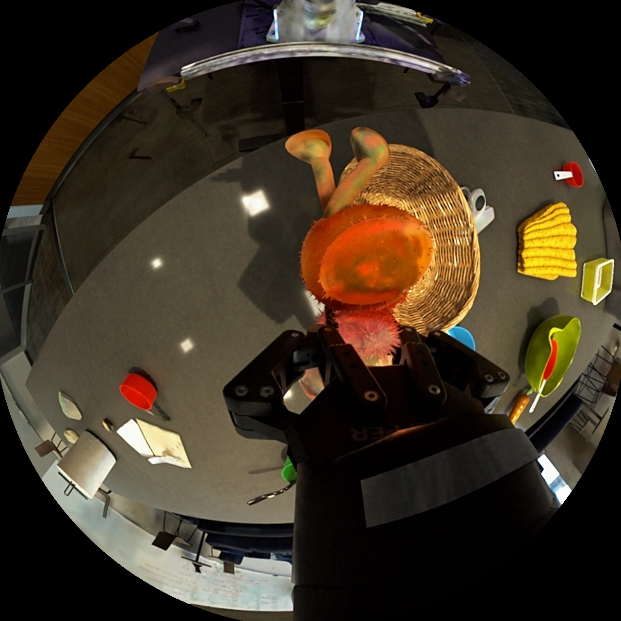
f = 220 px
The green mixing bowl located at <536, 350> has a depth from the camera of 0.257 m.
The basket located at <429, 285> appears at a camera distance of 0.268 m.
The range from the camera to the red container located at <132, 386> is 0.274 m.
